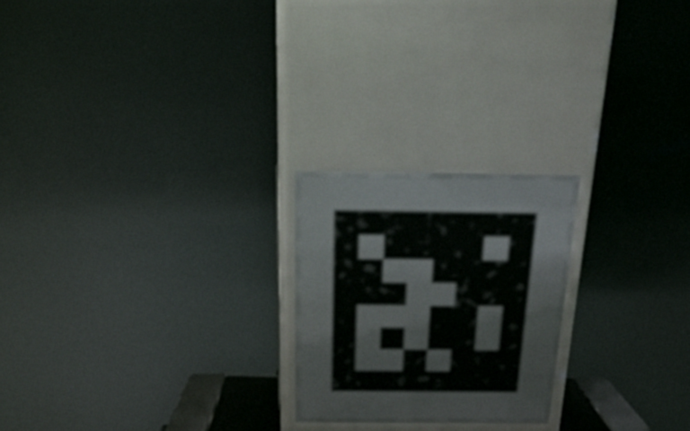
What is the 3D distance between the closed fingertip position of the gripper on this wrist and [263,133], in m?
0.053

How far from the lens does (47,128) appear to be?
0.103 m

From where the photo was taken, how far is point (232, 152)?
10.5 centimetres

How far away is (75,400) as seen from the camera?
117 mm

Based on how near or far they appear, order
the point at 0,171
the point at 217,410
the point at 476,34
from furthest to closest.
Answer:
1. the point at 0,171
2. the point at 217,410
3. the point at 476,34

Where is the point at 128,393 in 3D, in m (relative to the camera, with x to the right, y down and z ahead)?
(-0.044, 0.036, 0.117)

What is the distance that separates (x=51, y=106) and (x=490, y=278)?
0.084 meters

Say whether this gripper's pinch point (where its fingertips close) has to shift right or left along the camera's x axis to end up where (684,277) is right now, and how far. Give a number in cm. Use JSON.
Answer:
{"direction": "right", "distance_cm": 5.9}

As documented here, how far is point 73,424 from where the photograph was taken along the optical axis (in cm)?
11.8

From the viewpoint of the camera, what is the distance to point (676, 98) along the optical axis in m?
0.104

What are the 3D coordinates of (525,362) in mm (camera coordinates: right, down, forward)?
(18, 15, 59)

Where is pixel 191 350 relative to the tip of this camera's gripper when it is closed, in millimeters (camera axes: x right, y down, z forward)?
(-38, -3, 29)

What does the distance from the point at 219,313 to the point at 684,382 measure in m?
0.095

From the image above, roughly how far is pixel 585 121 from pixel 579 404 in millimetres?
40

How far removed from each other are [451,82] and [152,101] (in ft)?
0.221

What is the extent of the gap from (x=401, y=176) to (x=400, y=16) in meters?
0.014

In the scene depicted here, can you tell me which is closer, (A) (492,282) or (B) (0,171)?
(A) (492,282)

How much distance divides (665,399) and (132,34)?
12.6cm

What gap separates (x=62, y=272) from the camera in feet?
0.362

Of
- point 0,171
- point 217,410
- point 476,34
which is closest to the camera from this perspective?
point 476,34

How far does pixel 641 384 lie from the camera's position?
0.119 m

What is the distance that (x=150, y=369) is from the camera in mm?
116

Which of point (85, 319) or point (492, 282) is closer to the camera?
point (492, 282)

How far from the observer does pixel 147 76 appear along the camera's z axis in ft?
0.333

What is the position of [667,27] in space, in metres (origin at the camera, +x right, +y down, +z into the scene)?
(0.056, -0.033, 0.101)

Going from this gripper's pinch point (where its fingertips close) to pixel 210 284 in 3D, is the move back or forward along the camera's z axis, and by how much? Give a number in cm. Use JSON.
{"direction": "forward", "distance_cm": 2.5}

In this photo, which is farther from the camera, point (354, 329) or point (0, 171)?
point (0, 171)
